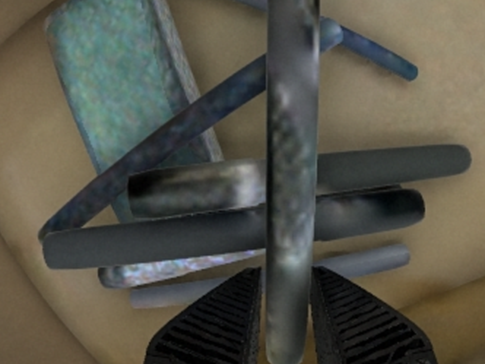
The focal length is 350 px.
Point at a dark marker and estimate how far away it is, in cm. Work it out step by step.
Position in the image: (227, 183)
Endpoints: (194, 163), (200, 213)
Apparent size = sqrt((200 - 194)^2 + (213 - 163)^2) = 50 px
Real size ≈ 1.5 cm
Distance = focal length * real size / apparent size = 350 * 1.5 / 50 = 10.5 cm
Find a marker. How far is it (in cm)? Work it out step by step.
Position in the image: (285, 84)
Endpoints: (265, 105), (318, 105)
Apparent size = 318 - 265 = 53 px
Real size ≈ 1.4 cm
Distance = focal length * real size / apparent size = 350 * 1.4 / 53 = 9.2 cm
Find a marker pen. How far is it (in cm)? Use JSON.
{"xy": [178, 243], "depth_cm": 11.1}
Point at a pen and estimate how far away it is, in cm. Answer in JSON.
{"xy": [72, 212], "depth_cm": 11.4}
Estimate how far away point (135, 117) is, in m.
0.115
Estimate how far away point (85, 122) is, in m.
0.115
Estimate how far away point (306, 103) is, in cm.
8.9
